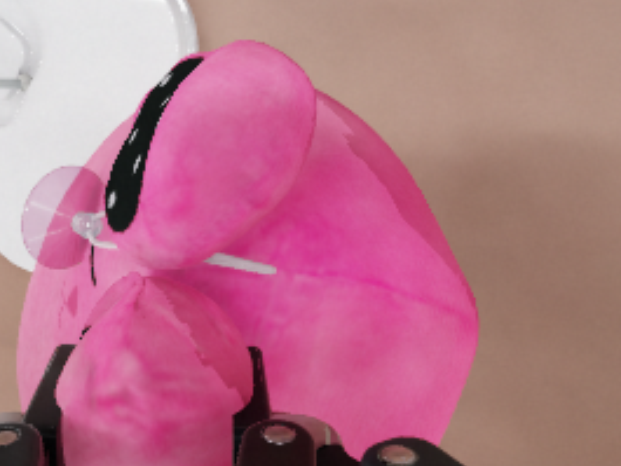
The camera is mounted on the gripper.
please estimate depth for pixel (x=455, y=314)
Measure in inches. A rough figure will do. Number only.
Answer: 8
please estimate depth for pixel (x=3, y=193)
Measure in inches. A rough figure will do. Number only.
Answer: 19
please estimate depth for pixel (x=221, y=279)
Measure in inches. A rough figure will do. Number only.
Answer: 7
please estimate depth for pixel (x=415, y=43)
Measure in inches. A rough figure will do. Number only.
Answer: 15
